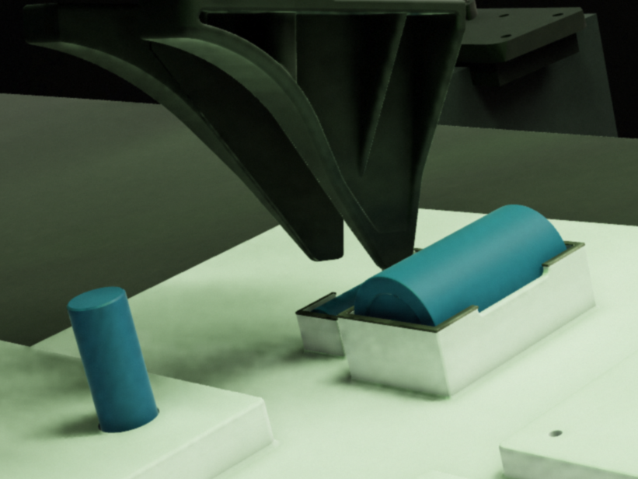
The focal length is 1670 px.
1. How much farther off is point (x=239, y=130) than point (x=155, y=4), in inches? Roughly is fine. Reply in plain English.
Point (x=239, y=130) is farther from the camera than point (x=155, y=4) by 3 in.
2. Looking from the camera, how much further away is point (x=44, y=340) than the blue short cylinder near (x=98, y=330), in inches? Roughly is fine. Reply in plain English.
Compared with the blue short cylinder near (x=98, y=330), point (x=44, y=340) is farther from the lens by 5 in.
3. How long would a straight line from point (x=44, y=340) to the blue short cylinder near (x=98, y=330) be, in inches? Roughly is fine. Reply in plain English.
Measured point to point, point (x=44, y=340) and the blue short cylinder near (x=98, y=330) are 6 in apart.
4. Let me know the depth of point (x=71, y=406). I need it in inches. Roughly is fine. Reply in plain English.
From the lens, point (x=71, y=406) is about 19 in away.
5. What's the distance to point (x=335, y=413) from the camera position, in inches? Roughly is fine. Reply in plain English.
Looking through the camera, point (x=335, y=413) is about 18 in away.
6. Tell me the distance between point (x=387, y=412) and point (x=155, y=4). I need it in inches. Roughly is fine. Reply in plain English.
Point (x=387, y=412) and point (x=155, y=4) sit about 5 in from each other.
